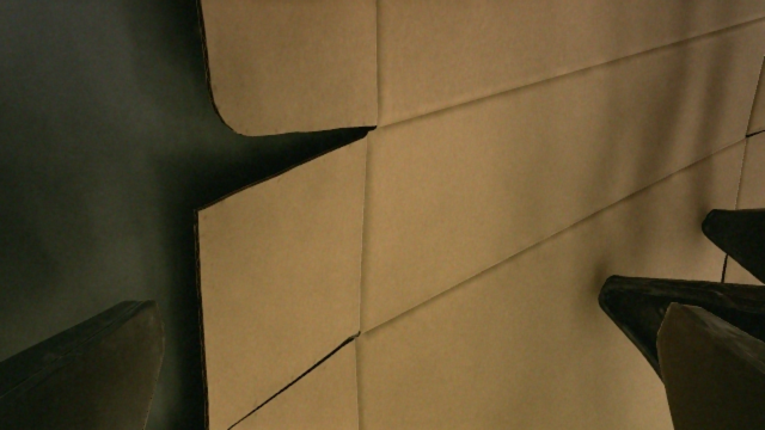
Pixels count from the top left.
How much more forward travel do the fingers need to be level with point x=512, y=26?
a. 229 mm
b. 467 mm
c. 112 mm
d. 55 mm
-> c.
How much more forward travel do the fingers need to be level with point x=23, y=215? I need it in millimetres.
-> 14 mm
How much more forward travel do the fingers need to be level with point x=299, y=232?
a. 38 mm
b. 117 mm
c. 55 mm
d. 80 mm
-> a.
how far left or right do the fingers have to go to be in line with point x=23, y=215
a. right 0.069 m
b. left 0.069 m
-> b.
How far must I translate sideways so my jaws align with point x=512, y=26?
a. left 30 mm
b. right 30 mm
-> b.
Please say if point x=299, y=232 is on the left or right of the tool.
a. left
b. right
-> a.
